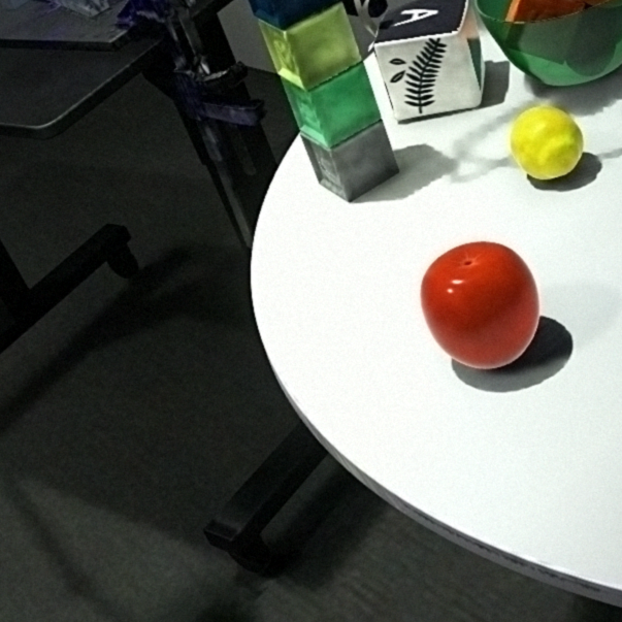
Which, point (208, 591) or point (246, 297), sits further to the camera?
point (246, 297)

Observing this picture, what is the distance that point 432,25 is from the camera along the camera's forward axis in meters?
1.061

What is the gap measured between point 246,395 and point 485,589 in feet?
2.175

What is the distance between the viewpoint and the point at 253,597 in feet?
5.730

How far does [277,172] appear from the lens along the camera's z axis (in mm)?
1113

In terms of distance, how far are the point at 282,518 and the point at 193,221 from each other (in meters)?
1.021

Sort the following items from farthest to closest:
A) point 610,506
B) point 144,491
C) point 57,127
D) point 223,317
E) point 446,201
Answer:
point 223,317 → point 144,491 → point 57,127 → point 446,201 → point 610,506

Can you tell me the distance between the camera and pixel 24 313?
2359 mm

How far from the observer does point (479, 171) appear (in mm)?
1001

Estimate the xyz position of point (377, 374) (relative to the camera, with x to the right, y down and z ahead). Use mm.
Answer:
(45, 44, 836)

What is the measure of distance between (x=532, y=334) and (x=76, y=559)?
1325 millimetres

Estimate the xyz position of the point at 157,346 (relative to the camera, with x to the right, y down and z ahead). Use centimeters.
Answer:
(-29.6, 6.8, 235.9)

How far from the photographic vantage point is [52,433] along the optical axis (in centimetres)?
224.5

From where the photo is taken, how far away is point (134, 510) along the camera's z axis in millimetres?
1992

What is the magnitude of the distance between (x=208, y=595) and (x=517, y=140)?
104.8 cm

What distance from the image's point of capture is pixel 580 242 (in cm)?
87.9

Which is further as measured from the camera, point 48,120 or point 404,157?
point 48,120
